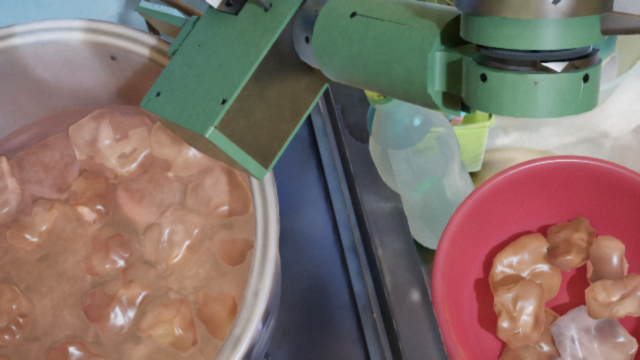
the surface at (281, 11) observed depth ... 44.2cm
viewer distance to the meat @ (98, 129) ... 70.3cm
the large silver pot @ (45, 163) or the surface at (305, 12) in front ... The surface at (305, 12)
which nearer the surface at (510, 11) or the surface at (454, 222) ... The surface at (510, 11)
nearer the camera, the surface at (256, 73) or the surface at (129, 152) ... The surface at (256, 73)
